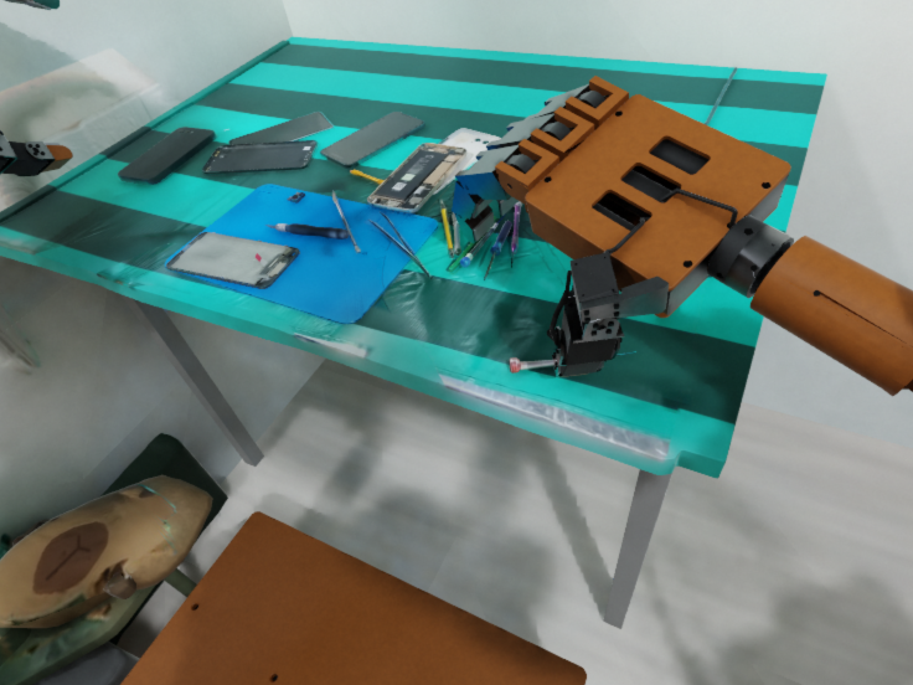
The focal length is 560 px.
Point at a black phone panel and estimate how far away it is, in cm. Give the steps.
Position in the image: (223, 164)
Opposite edges: (208, 159), (313, 154)
Span in pixels = √((313 − 208)² + (159 − 154)²) = 105 px
Physical span ≈ 16.1 cm
Depth = focal length × physical span / span in pixels = 560 × 16.1 / 105 = 85.9 cm
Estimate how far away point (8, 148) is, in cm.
56.0
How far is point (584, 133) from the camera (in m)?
0.394
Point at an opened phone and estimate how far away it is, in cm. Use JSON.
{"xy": [407, 185], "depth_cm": 71.4}
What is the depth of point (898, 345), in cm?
28.6
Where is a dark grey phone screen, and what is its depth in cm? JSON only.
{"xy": [319, 119], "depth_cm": 89.2}
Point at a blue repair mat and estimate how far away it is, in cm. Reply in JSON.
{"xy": [338, 286], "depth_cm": 61.1}
